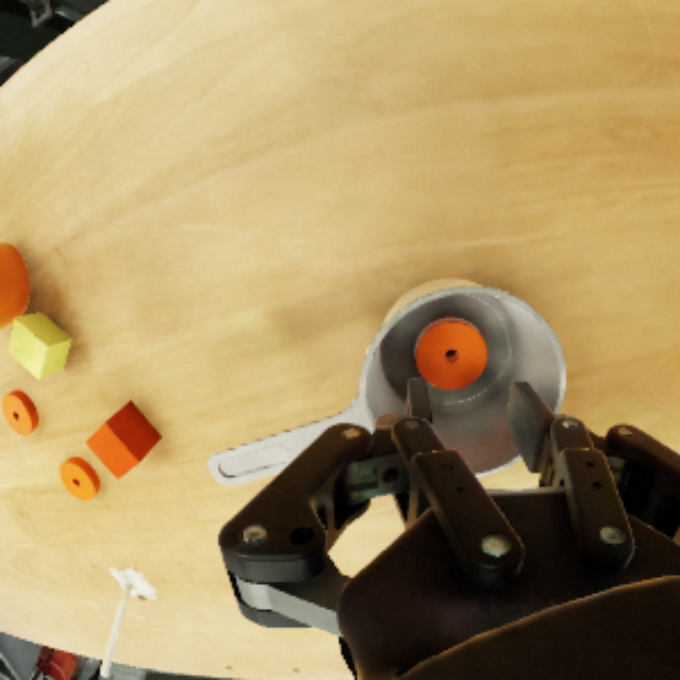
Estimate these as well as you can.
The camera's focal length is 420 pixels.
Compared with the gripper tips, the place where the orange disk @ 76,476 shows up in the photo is lower.
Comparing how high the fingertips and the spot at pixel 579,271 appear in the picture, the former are lower.
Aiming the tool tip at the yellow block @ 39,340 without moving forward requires 0.24m to the left and 0.02m up.
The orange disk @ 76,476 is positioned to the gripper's left.
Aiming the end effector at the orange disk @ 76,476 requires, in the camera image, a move down.
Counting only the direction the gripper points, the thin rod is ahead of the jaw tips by 0.05m.
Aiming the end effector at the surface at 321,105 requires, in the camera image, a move up.
